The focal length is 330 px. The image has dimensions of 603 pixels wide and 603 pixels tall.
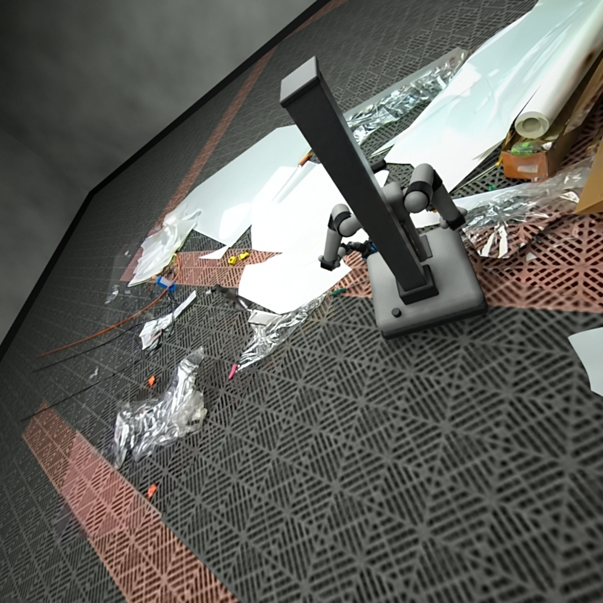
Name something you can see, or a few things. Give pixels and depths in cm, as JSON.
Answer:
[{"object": "white sheet", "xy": [297, 278], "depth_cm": 225.7}, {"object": "unrolled white film", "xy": [549, 31], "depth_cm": 188.3}, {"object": "crumpled clear film", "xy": [161, 413], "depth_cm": 235.2}]

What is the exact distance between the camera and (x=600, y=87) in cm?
152.2

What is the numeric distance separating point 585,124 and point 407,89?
142.5 cm

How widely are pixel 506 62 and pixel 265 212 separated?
1.985m

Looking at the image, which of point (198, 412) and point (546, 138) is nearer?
point (546, 138)

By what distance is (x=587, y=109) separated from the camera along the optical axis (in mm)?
1504

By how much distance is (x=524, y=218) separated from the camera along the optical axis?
152.7 cm

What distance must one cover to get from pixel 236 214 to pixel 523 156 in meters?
2.452

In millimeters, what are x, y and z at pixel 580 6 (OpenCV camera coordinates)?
(1554, -1646, 1824)

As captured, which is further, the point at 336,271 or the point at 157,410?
the point at 157,410

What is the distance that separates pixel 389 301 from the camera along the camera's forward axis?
158.1 cm

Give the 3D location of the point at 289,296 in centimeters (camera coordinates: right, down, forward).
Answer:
(-8.2, -3.4, 222.0)

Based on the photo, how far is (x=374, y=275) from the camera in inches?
67.25

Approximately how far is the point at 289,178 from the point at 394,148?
3.406 ft

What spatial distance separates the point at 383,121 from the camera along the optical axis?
2639 mm

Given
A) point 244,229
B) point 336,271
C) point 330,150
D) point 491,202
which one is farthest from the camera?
point 244,229

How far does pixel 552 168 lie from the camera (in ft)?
5.239

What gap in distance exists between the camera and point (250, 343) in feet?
7.358
